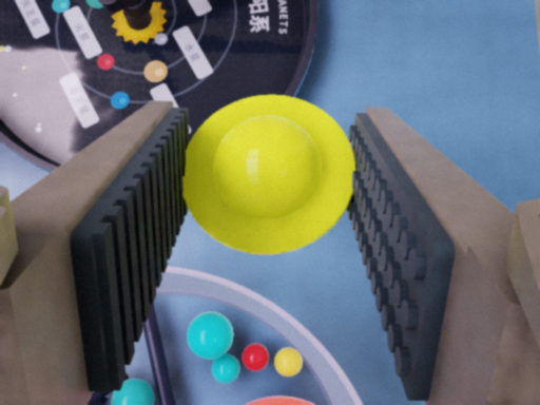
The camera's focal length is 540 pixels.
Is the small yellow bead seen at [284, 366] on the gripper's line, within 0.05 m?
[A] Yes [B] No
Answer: B
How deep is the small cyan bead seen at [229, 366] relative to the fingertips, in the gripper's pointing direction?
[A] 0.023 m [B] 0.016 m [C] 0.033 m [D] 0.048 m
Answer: C
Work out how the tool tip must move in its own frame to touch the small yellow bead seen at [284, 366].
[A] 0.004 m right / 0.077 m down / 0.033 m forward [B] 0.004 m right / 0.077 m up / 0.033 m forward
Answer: A
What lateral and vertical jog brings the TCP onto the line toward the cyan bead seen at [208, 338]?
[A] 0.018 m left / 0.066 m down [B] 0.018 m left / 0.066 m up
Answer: A
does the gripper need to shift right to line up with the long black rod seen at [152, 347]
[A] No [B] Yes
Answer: A
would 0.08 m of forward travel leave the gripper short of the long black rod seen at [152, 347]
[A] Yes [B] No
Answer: B
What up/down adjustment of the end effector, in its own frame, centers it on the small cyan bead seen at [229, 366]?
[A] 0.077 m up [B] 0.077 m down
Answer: B
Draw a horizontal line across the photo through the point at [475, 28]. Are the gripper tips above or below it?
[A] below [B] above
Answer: A
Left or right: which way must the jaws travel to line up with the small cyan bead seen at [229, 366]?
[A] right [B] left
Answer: B
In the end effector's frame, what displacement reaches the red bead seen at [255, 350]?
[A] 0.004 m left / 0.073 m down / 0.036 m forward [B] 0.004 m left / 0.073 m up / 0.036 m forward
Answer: A
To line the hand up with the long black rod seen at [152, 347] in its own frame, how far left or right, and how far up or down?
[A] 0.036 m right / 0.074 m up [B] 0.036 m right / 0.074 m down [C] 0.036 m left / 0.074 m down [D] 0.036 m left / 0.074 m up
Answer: C
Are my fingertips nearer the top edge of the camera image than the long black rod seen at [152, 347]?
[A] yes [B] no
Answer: A
